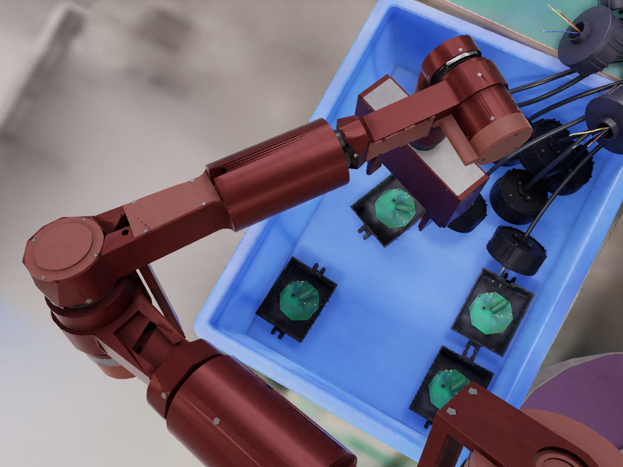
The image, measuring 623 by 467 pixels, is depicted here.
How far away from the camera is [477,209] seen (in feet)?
2.996

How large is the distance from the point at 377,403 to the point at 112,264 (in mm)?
484

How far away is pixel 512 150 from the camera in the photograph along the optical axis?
2.006ft

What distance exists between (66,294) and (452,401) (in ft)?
1.014

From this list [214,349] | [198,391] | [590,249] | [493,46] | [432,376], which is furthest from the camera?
[432,376]

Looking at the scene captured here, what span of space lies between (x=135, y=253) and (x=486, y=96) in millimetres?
309

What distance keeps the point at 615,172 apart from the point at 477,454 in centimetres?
56.8

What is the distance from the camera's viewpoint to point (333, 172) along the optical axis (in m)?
0.563

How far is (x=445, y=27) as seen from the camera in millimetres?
844

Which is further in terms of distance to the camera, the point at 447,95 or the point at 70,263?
the point at 447,95

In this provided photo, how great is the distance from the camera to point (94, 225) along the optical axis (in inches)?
21.52

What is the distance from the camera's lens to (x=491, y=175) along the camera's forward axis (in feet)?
3.150

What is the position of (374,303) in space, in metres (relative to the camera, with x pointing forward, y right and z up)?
(0.942, 0.084, -0.093)

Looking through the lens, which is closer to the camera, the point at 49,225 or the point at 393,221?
the point at 49,225

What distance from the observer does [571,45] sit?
0.773m

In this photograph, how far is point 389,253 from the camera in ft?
3.129

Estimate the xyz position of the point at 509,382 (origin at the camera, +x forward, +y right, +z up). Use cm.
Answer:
(77.8, 21.9, -16.5)
